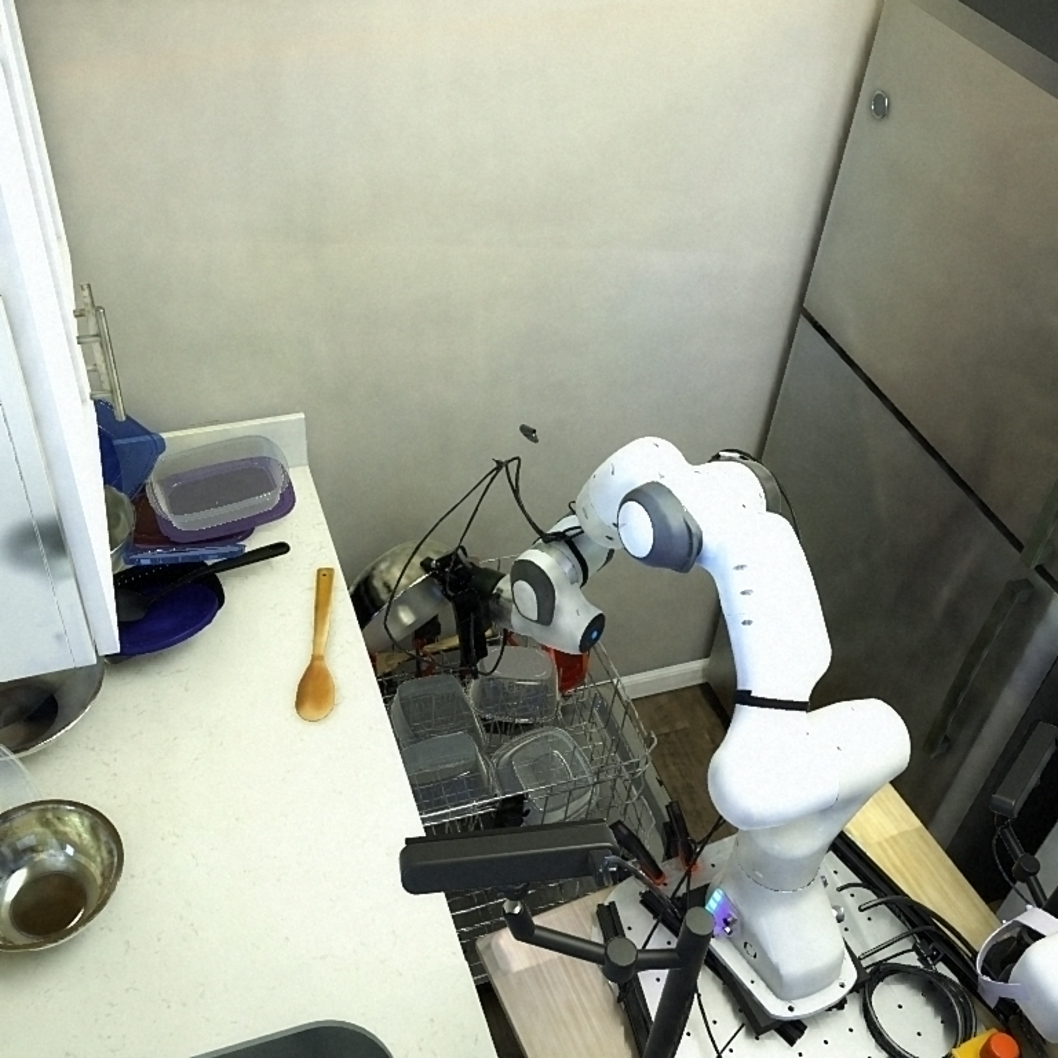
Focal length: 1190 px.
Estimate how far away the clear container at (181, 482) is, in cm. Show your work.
True span ~ 22.5 cm
Edges: (150, 501), (287, 464)
Span in the image = sqrt((287 - 150)**2 + (501 - 464)**2) = 142 px
Depth = focal length * true span / span in the image = 1190 * 22.5 / 142 = 188.6 cm
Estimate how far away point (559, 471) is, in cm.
232.8
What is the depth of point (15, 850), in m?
1.481
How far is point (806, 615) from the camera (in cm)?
134.9
